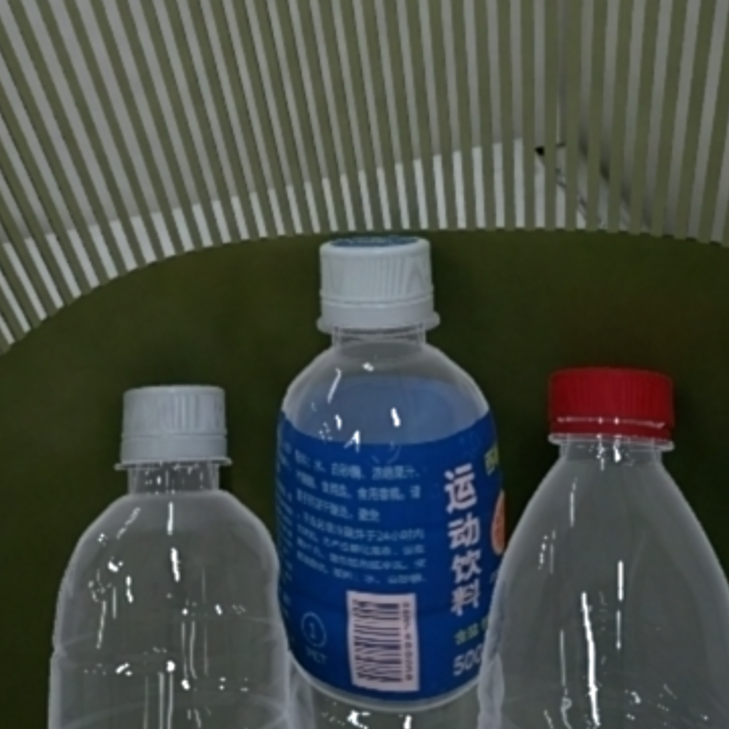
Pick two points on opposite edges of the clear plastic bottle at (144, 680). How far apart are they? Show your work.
Actual size ≈ 6.2 cm
Opposite edges: (50, 680), (289, 680)
Apparent size = 289 - 50 = 239 px
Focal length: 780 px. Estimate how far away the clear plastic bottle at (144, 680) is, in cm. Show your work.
Depth = focal length × actual size / apparent size = 780 × 6.2 / 239 = 20.2 cm
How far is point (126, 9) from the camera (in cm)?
20.0
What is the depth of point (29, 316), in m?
0.212
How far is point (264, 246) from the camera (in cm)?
23.4
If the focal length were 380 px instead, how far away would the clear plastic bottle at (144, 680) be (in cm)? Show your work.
Depth = focal length × actual size / apparent size = 380 × 6.2 / 239 = 9.9 cm
